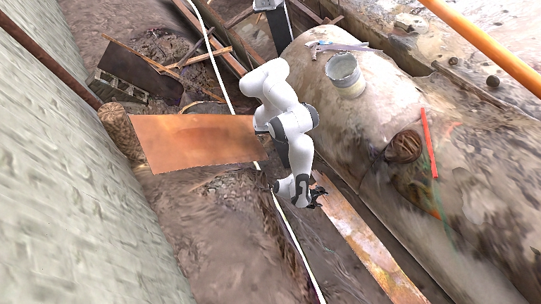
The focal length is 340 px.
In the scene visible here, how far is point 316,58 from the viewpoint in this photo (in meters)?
2.164

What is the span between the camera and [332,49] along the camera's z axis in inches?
84.67

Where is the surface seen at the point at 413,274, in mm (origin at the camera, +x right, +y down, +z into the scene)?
(736, 634, 1778)

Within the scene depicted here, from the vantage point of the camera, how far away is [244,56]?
9.347 ft

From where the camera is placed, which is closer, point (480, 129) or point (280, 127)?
point (280, 127)

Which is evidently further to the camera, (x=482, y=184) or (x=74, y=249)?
(x=482, y=184)

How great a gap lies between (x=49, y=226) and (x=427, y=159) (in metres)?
1.526

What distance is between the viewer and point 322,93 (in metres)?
2.074

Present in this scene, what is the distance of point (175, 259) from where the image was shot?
1434 mm

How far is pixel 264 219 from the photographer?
5.295ft

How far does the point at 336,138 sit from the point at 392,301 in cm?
90.3

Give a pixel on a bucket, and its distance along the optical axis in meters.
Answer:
(341,74), 2.006 meters

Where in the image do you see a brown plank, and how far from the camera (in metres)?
(182, 149), 1.640 metres

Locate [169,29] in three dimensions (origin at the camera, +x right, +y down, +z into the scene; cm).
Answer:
(-83.1, -100.5, 283.2)

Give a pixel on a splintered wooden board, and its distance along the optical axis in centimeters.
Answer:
[353,222], 191.4 centimeters

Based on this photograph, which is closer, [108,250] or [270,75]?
[108,250]

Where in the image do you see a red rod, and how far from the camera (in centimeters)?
[432,155], 161.5 centimeters

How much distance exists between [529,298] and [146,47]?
272.8cm

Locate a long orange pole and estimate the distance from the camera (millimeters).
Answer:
[520,74], 1727 millimeters

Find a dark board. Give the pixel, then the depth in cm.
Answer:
(133, 74), 231.0 cm

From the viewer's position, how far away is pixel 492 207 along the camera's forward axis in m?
1.480

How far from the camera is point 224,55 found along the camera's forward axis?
2464 mm

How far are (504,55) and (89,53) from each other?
2.622 meters
